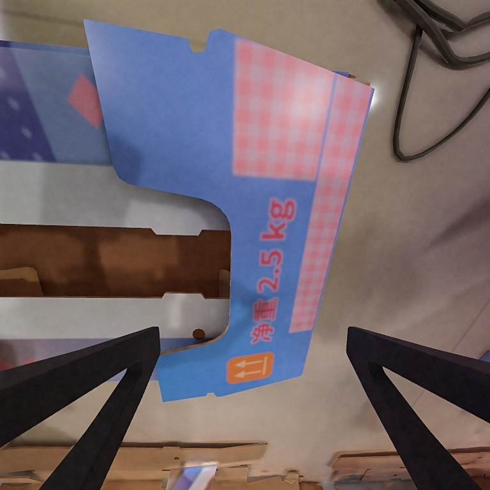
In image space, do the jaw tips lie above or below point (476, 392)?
above
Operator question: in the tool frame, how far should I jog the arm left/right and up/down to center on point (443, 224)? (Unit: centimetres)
25.1 cm right, 5.2 cm up
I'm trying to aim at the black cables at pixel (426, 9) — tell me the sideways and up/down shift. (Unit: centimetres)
14.4 cm right, 22.7 cm up
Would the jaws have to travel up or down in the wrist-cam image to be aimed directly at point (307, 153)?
up
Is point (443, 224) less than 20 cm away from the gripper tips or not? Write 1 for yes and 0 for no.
0
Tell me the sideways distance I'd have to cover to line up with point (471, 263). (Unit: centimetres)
31.9 cm right
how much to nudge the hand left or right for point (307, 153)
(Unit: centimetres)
3.1 cm right
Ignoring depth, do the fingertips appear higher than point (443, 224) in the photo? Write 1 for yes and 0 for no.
0
